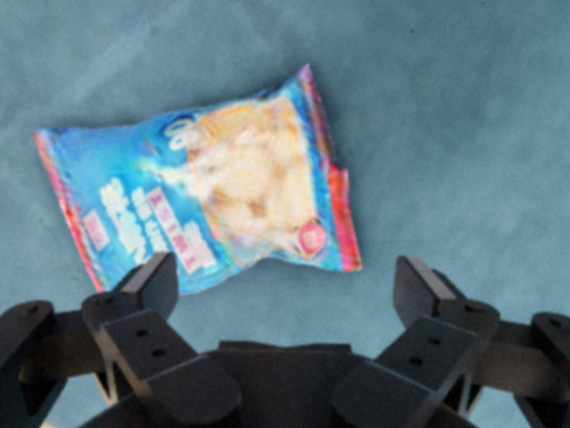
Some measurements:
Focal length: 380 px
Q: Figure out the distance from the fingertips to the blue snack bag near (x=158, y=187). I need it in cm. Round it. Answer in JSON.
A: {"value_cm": 9}
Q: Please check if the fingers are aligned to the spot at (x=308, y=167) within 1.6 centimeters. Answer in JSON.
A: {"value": false}
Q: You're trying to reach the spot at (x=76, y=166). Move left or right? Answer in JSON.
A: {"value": "left"}
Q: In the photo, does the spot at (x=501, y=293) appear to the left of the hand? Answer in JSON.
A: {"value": false}
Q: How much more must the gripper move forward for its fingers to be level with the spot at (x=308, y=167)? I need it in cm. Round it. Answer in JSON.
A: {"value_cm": 8}
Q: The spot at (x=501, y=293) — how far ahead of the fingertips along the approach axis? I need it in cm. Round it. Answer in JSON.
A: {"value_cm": 9}
